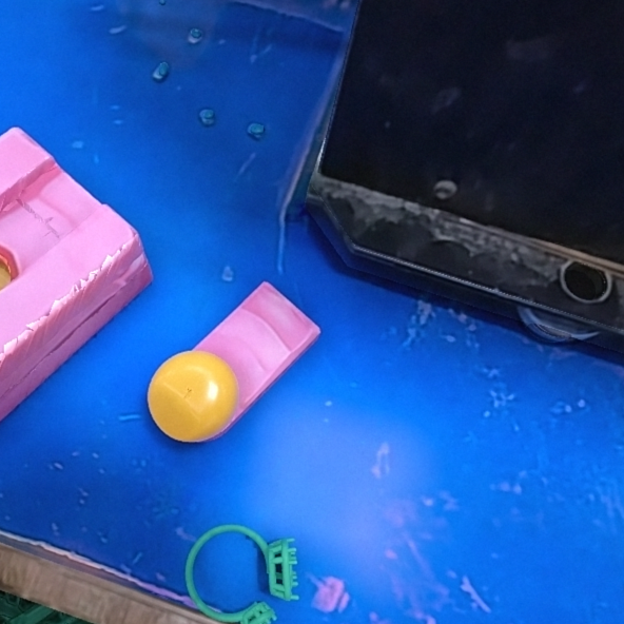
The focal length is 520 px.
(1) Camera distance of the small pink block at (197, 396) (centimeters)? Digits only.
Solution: 11.2
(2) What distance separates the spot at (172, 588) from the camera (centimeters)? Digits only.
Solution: 11.5
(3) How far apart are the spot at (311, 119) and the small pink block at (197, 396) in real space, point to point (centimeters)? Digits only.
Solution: 10.2
